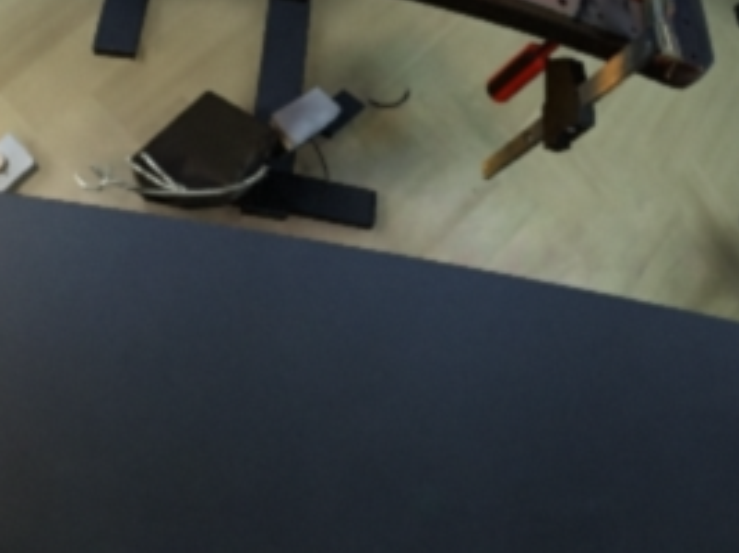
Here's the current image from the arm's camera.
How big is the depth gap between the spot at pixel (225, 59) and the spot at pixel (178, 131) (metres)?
0.167
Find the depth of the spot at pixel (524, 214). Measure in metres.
1.210
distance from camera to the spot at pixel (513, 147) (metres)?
0.552
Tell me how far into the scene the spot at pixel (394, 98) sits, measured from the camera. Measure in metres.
1.162
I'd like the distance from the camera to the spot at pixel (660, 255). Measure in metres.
1.311
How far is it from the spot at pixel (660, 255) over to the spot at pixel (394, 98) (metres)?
0.686
